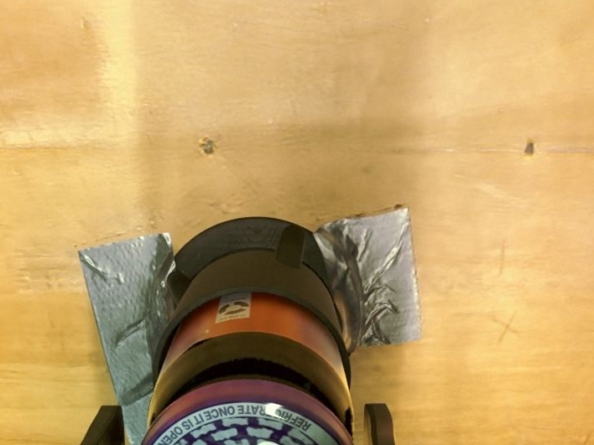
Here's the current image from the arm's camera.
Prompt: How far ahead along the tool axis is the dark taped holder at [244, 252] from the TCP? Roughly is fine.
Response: 7 centimetres

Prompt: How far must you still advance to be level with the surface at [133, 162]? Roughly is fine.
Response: 8 centimetres

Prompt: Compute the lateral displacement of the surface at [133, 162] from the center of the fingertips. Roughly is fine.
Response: left: 6 centimetres

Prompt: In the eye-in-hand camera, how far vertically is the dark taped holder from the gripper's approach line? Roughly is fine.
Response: up: 5 centimetres

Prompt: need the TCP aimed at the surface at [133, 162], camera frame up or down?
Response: up

